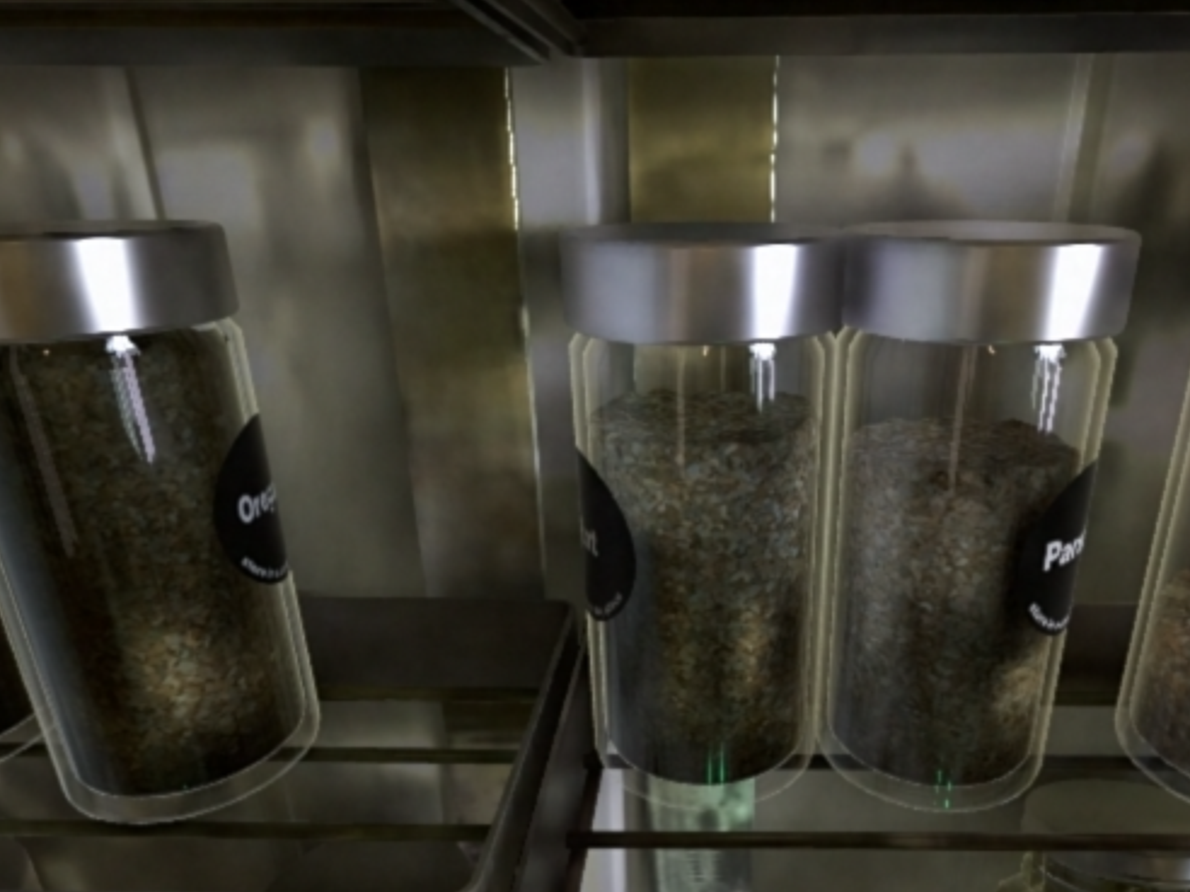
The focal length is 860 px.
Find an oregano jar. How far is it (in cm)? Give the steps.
Pixel: (170, 658)
Edges: (37, 220), (246, 795)
Apparent size = √((246 − 37)² + (795 − 220)²) = 612 px
Actual size ≈ 9.1 cm
Depth = focal length × actual size ÷ apparent size = 860 × 9.1 ÷ 612 = 12.8 cm
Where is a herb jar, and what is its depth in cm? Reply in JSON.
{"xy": [746, 363], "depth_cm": 11.6}
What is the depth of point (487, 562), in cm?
17.8
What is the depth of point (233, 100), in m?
0.15
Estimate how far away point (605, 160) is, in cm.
15.4
